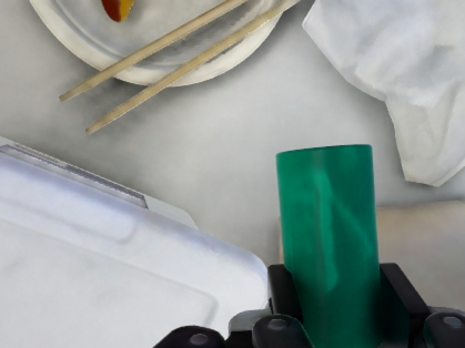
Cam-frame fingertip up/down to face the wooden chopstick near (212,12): Up.
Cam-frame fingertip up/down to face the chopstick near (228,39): Up.
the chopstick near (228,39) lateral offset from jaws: Left: 1.3 inches.
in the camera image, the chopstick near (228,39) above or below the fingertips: Above.
